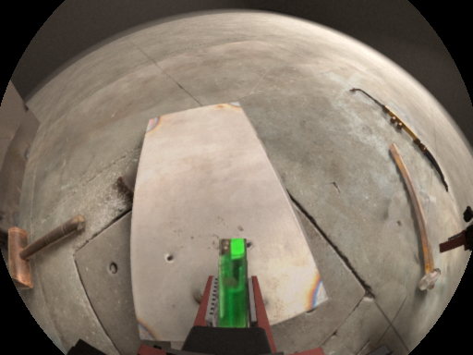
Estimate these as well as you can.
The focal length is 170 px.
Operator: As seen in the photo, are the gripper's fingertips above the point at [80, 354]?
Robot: Yep.
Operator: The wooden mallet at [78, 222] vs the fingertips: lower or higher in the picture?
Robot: Higher.
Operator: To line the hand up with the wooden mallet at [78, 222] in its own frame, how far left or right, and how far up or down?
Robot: 11.0 in to the left, 0.4 in down.
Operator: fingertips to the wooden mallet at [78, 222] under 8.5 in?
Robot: Nope.
